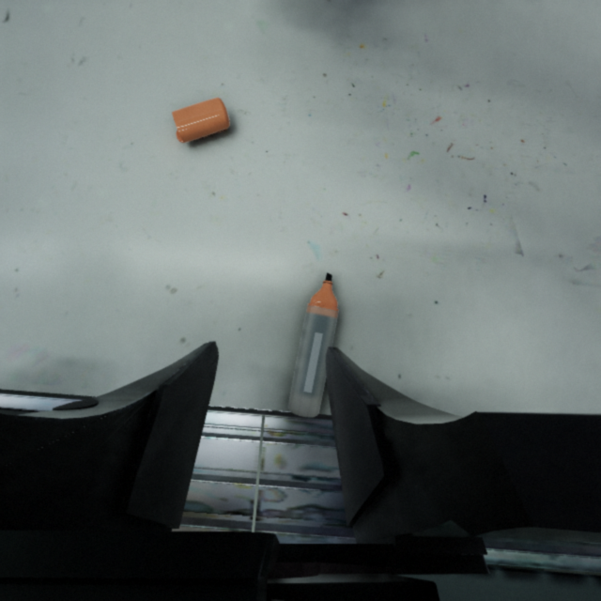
Between the spot at (289,115) and the grey pen at (304,384), the greater distance from the camera belongs to the spot at (289,115).
Ranking the spot at (357,131) and the spot at (132,462) by depth, the farther comes out as the spot at (357,131).
Seen from the camera, of the spot at (463,468) and the spot at (42,214) the further one is the spot at (42,214).
Of the two, the spot at (450,477) and the orange pen cap at (201,125), the farther is the orange pen cap at (201,125).
The 3D distance between the orange pen cap at (201,125) and the spot at (463,468) comes to 10.3 inches.
The depth of the spot at (423,164) is 9.5 inches.
